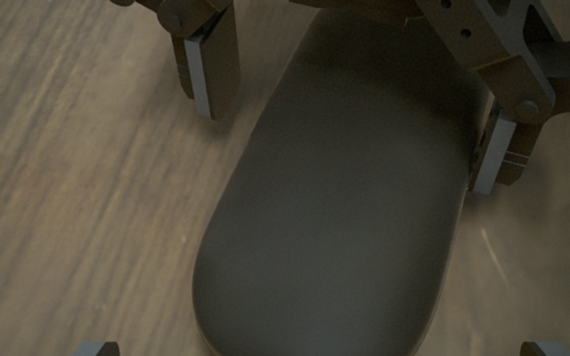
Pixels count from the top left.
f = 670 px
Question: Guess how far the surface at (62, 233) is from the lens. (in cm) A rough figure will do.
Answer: 23 centimeters.

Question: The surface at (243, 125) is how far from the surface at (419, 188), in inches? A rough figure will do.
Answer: 3 inches.

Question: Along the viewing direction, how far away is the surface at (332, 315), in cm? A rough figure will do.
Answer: 17 centimeters.

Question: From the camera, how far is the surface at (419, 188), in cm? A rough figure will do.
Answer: 19 centimeters.

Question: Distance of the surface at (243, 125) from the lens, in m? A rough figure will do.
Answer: 0.25 meters.

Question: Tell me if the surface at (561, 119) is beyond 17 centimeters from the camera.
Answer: Yep.

